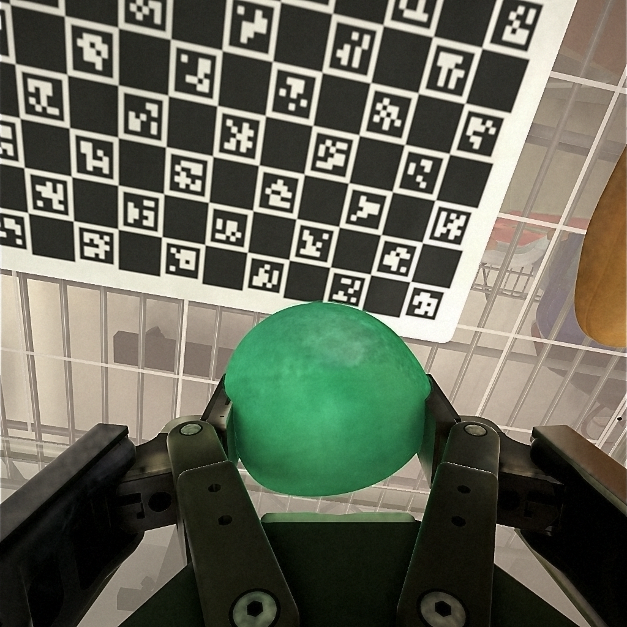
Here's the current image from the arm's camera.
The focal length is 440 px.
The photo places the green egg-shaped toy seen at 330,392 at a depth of 4.6 in.
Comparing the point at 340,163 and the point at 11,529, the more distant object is the point at 340,163.
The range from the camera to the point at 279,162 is 7.5 in.
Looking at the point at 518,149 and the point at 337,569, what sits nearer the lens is the point at 337,569.
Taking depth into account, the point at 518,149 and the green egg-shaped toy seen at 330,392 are 5.6 in apart.
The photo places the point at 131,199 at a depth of 7.7 in.
